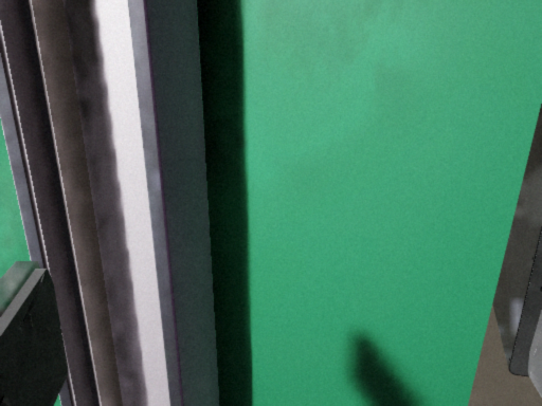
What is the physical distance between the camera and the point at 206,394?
0.26 meters

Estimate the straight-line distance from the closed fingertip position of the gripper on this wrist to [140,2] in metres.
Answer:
0.11

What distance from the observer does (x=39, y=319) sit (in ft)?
0.31

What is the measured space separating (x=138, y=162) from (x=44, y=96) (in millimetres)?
46

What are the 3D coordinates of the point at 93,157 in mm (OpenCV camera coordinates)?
(-75, -19, 238)

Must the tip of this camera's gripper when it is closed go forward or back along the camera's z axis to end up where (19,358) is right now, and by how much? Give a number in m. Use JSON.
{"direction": "back", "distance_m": 0.017}

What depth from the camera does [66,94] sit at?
8.87 inches

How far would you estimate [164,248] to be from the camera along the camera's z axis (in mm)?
198

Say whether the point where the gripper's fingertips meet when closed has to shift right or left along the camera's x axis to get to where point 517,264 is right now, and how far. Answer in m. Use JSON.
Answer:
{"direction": "right", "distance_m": 0.344}

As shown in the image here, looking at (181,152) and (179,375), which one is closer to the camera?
(181,152)

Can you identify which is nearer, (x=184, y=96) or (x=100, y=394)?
(x=184, y=96)

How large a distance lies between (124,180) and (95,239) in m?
0.03

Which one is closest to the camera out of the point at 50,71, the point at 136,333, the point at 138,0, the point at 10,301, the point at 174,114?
the point at 10,301

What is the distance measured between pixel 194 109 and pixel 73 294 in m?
0.10

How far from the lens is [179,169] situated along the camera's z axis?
7.94 inches

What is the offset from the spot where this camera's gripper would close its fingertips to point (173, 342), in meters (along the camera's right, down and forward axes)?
(-0.043, 0.031, 0.112)

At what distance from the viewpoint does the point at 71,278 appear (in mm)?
241

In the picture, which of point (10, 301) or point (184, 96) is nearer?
point (10, 301)

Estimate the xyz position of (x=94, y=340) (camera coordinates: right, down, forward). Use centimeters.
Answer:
(-8.3, 6.5, 26.6)

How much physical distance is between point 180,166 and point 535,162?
67.3 centimetres

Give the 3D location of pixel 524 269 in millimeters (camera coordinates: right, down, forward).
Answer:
(342, 89, 758)

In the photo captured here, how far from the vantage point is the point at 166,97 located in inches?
7.28

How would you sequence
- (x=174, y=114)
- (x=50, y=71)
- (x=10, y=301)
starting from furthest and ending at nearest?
(x=50, y=71), (x=174, y=114), (x=10, y=301)

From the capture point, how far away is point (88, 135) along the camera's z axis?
23.4 cm

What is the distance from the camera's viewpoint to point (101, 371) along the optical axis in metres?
0.28

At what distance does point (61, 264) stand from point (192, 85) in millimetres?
94
